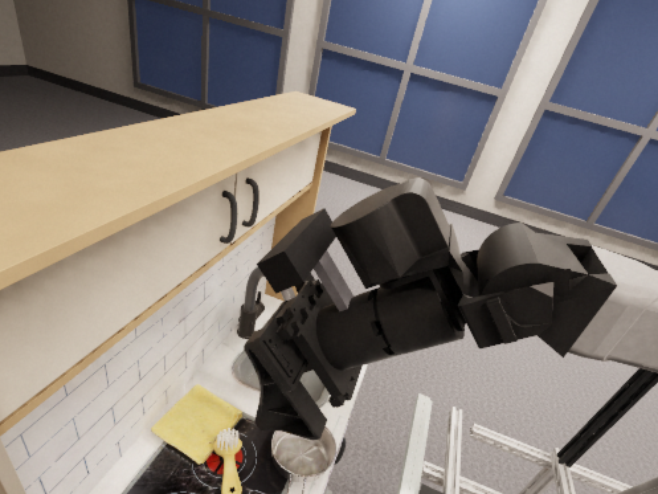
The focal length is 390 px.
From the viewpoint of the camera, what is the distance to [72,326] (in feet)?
0.912

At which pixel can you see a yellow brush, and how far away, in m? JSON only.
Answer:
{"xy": [227, 448], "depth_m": 0.524}

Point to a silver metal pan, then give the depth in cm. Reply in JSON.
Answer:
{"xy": [302, 452], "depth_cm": 56.5}

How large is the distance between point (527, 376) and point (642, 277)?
185.4 centimetres

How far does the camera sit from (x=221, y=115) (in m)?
0.467

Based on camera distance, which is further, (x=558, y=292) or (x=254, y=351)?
(x=254, y=351)

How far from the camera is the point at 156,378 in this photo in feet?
1.777

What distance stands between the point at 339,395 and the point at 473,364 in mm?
1703

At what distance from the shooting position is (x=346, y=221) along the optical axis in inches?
10.33

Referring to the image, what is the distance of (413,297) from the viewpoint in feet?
0.897

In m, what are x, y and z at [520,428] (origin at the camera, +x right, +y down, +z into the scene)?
(0.789, 0.747, 1.518)

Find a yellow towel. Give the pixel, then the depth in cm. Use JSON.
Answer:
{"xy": [191, 419], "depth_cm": 57.3}

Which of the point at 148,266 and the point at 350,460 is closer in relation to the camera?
the point at 148,266

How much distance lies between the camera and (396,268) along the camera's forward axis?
0.844ft

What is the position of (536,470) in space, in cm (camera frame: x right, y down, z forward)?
(77.3, 83.2, 135.5)

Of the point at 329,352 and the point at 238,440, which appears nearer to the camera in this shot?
the point at 329,352

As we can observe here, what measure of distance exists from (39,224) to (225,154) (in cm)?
17.8

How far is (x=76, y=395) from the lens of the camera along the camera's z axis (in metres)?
0.393

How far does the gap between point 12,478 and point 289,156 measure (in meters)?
0.475

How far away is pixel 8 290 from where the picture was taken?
0.224 metres
